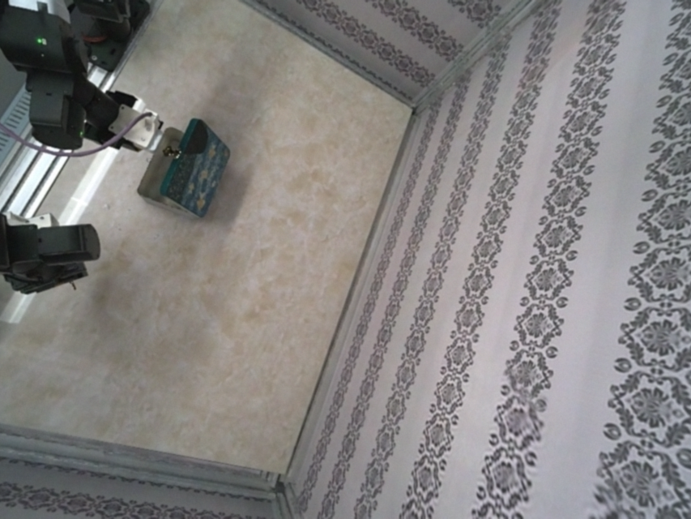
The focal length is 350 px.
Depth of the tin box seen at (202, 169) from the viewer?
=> About 29.8 inches
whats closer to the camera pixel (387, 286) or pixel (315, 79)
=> Pixel (387, 286)
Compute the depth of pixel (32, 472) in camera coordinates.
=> About 28.9 inches
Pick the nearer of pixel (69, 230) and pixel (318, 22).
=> Pixel (69, 230)
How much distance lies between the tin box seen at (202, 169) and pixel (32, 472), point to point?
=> About 27.1 inches
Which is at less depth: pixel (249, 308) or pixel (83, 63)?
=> Pixel (83, 63)
